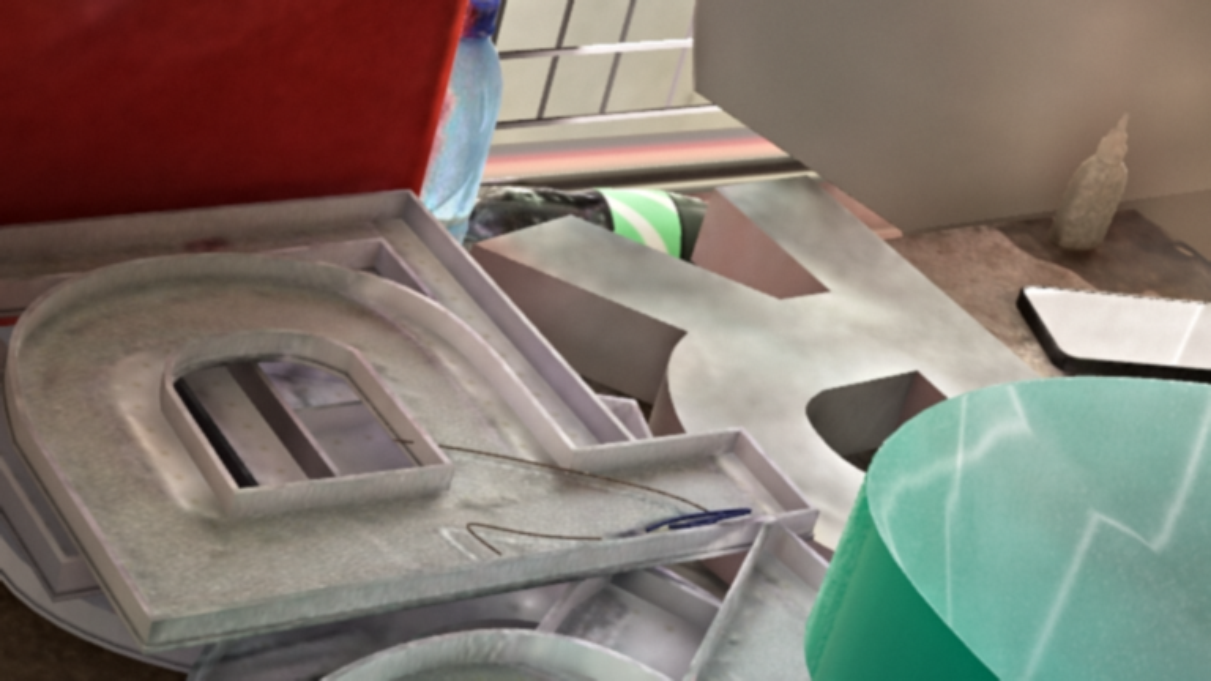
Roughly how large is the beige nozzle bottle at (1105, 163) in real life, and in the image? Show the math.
Actual span ≈ 9.8 cm
Endpoints: (1069, 250), (1129, 109)
Span in the image = sqrt((1129 - 1069)^2 + (250 - 109)^2) = 153 px
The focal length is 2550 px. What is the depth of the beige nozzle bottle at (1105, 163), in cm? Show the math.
Distance from the camera = focal length * actual span / span in the image = 2550 * 9.8 / 153 = 163.3 cm
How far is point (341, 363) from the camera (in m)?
1.15
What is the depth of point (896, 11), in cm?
152.3
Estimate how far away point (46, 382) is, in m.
1.08
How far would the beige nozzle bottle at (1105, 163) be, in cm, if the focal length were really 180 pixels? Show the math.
Distance from the camera = focal length * actual span / span in the image = 180 * 9.8 / 153 = 11.5 cm
